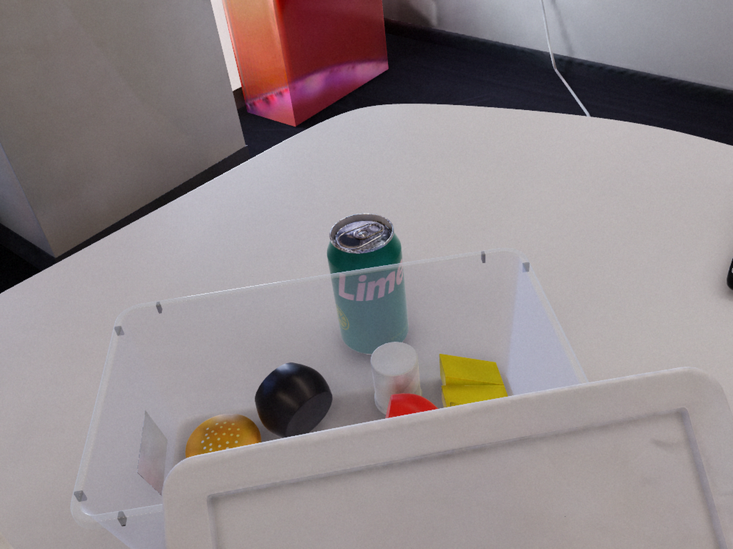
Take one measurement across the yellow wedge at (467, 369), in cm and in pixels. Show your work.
Real size ≈ 5.2 cm
Endpoints: (440, 369), (498, 369)
Apparent size = 498 - 440 = 58 px
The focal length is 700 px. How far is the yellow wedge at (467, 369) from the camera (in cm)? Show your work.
Distance = focal length * real size / apparent size = 700 * 5.2 / 58 = 62.8 cm
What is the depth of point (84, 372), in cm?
66.7
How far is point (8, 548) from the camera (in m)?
0.428
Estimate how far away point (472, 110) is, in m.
0.999
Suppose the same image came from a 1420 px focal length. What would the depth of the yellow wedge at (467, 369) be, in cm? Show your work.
Distance = focal length * real size / apparent size = 1420 * 5.2 / 58 = 127.3 cm
